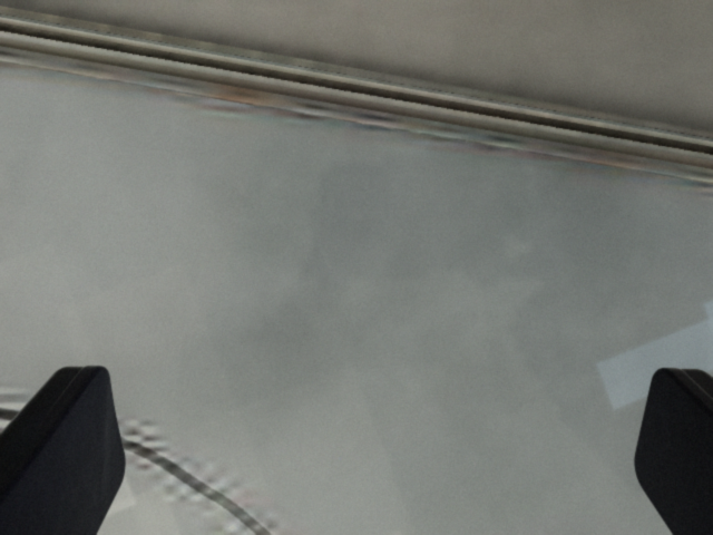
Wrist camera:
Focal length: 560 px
Depth to the surface at column 599, row 99, please.
(a) 6.6 in (b) 4.1 in
a
What's the range from the camera to the surface at column 682, row 41?
(a) 6.6 in (b) 4.5 in
a
Can you measure the surface at column 192, row 343 to the surface at column 628, row 533?
(a) 2.8 in (b) 5.2 in
b
